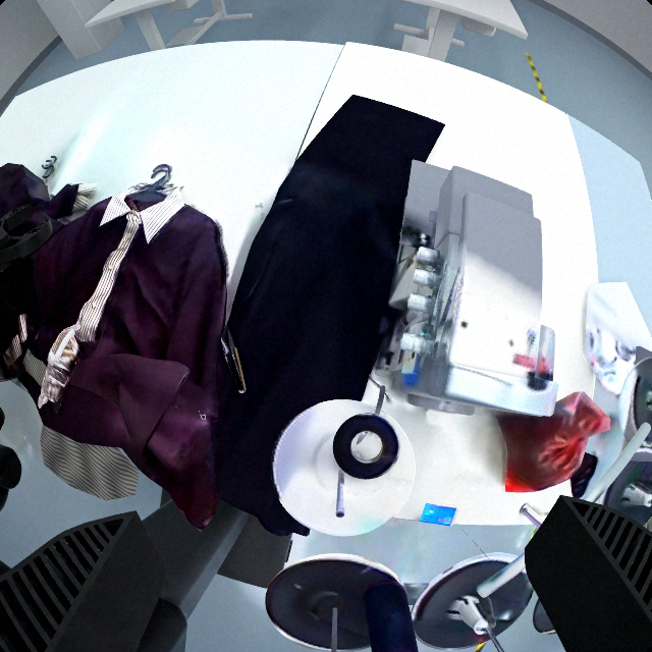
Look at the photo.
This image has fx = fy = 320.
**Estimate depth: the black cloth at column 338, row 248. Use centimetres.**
52.1

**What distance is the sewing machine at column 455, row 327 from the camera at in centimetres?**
30.7

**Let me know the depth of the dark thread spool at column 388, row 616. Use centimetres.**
15.7

